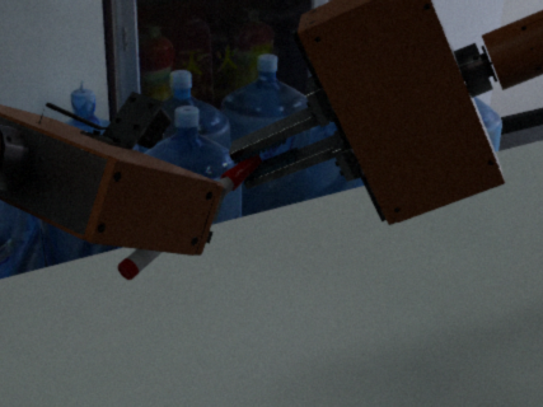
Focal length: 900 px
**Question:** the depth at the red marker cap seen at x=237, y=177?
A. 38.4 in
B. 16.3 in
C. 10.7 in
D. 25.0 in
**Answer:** D

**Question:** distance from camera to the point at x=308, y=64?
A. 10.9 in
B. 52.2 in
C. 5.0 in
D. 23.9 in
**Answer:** D

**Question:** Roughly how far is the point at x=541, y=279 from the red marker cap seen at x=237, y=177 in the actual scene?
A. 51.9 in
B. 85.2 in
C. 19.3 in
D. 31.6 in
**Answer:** C

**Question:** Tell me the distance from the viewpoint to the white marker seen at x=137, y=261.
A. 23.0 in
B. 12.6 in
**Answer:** A

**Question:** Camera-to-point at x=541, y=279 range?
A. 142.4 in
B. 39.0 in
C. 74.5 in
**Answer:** B

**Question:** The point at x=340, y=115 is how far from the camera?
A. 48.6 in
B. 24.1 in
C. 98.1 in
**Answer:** B

